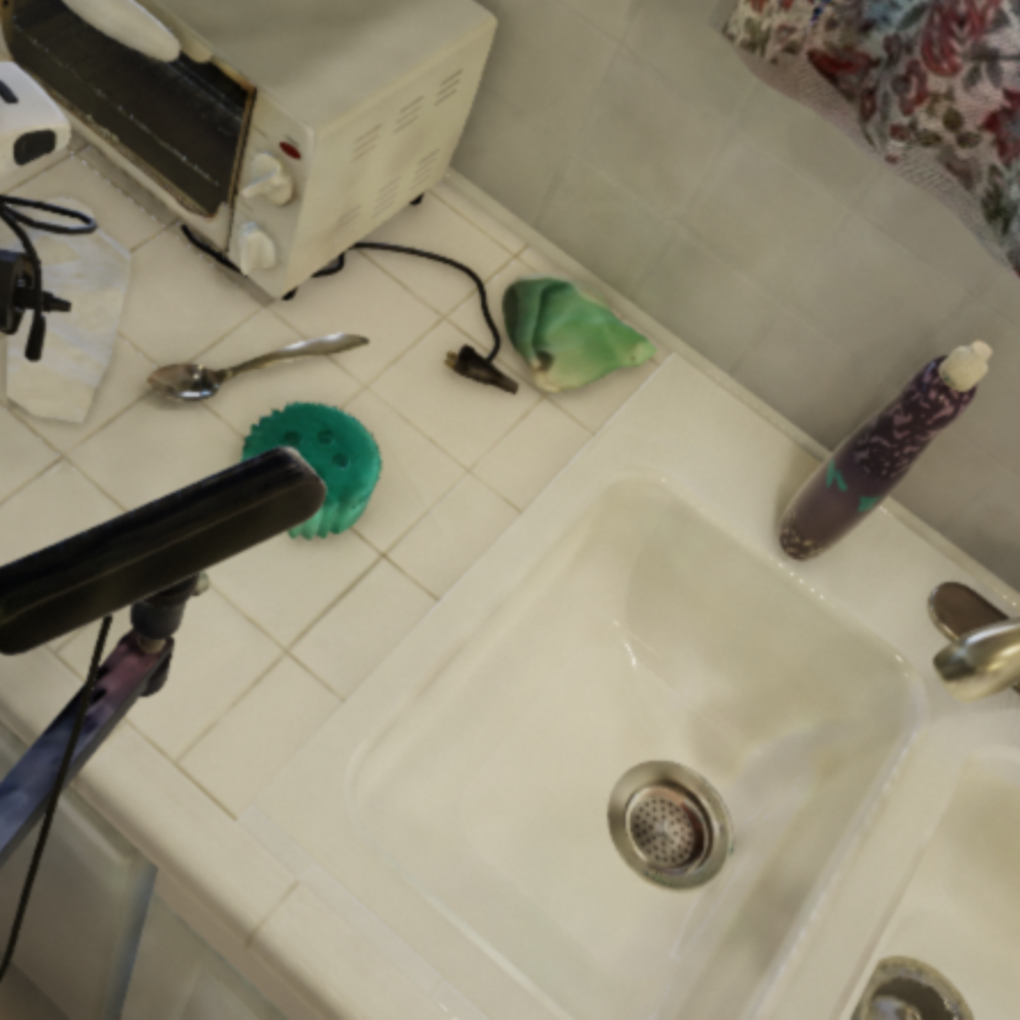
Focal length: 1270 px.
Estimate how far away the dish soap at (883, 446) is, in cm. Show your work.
Physical span ≈ 5.0 cm
Opposite edges: (861, 424), (909, 471)
Apparent span = √((909 - 861)² + (471 - 424)²) = 67 px
Distance from the camera = focal length · physical span / apparent span = 1270 · 5.0 / 67 = 94.8 cm
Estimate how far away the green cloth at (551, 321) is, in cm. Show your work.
Physical span ≈ 12.2 cm
Opposite edges: (511, 281), (604, 375)
Apparent span = √((604 - 511)² + (375 - 281)²) = 132 px
Distance from the camera = focal length · physical span / apparent span = 1270 · 12.2 / 132 = 117.4 cm
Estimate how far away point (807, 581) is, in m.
1.04
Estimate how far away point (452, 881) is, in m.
1.01
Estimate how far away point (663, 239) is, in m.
1.09
